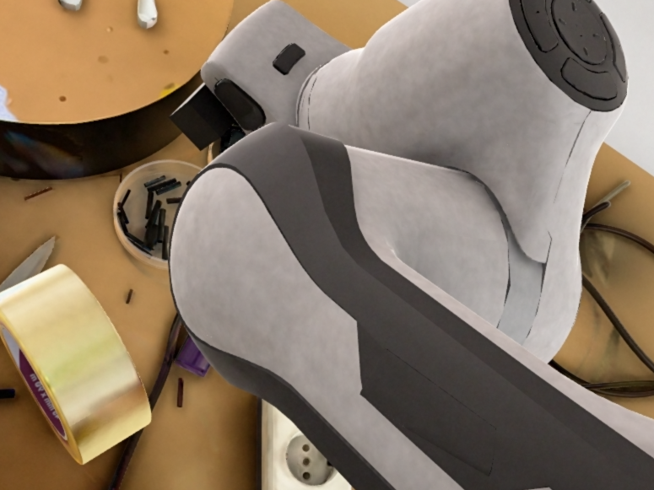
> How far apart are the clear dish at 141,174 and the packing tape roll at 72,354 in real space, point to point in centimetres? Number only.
22.0
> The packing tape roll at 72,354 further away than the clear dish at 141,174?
no
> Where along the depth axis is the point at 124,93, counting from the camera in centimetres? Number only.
55.8
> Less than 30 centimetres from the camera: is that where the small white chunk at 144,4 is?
no
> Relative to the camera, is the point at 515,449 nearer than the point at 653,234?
yes
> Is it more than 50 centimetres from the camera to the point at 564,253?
no
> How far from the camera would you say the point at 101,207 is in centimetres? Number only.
59.9
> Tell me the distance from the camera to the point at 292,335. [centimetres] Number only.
24.0
